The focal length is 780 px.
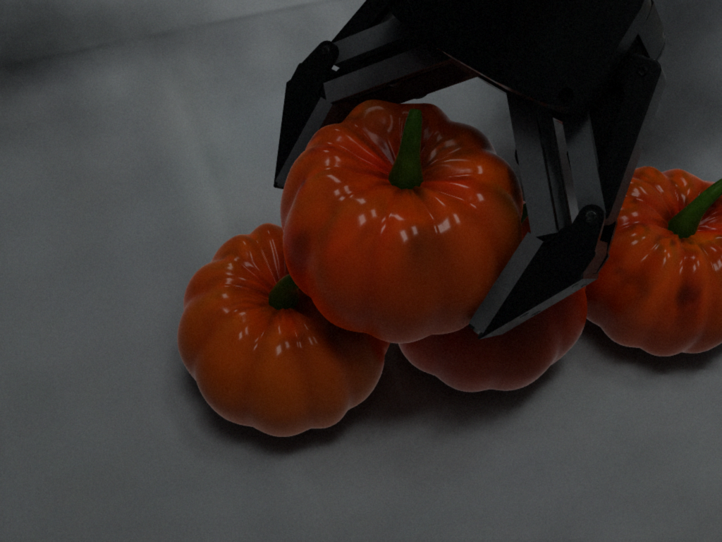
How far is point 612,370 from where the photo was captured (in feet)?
1.150

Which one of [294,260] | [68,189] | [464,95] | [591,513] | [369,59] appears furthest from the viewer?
[464,95]

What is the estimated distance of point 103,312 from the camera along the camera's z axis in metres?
0.361

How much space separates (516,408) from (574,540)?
5.9 centimetres

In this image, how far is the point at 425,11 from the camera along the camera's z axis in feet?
0.832

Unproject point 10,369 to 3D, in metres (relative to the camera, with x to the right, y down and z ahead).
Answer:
(-0.154, 0.043, 0.342)

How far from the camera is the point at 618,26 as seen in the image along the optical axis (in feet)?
0.741

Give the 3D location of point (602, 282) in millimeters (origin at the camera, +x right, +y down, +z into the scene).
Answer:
(101, 5, 326)

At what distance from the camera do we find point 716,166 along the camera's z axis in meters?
0.429

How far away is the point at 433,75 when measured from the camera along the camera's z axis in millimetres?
276

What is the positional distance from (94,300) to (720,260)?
0.276 metres

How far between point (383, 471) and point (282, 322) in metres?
0.080

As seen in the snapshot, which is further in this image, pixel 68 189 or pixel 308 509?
pixel 68 189

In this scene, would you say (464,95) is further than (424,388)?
Yes

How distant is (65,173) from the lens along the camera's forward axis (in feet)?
1.350

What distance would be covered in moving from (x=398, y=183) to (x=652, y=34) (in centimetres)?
9.3

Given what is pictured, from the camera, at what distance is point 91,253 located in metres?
0.381
